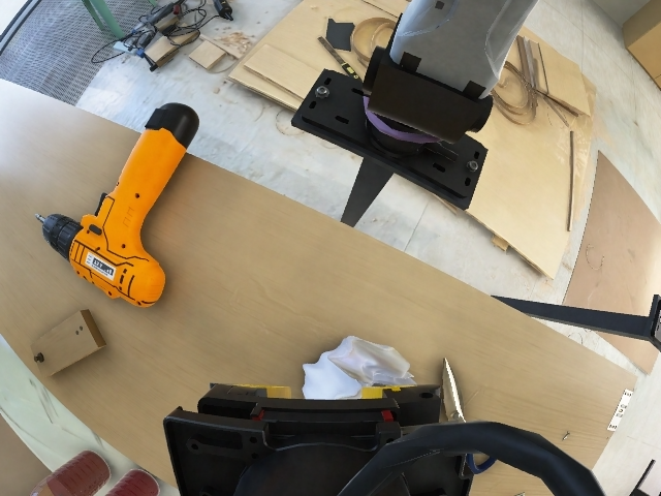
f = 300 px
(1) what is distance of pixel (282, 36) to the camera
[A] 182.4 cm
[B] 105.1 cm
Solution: [B]
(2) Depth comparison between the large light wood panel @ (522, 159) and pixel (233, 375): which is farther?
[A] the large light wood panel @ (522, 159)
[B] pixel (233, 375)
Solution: [A]
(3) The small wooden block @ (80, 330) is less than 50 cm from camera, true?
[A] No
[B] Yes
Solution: [B]
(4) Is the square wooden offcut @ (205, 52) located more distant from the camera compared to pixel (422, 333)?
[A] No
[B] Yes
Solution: [B]
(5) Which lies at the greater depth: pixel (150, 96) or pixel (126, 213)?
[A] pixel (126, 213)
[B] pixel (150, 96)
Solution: [B]
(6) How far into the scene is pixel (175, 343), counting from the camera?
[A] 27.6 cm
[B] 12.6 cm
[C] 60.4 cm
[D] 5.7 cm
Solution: [A]
